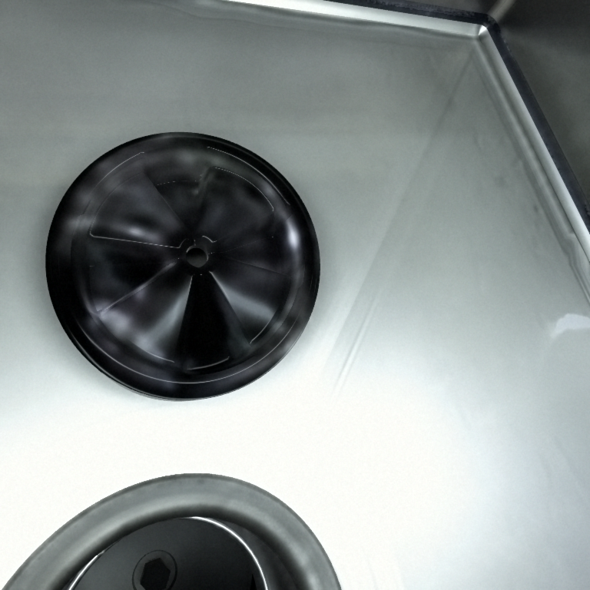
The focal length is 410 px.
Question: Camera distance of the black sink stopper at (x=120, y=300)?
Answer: 12.9 cm.

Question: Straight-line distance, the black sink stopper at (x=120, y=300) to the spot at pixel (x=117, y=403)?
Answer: roughly 3.6 cm

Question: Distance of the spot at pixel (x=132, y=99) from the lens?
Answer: Approximately 17.4 cm.

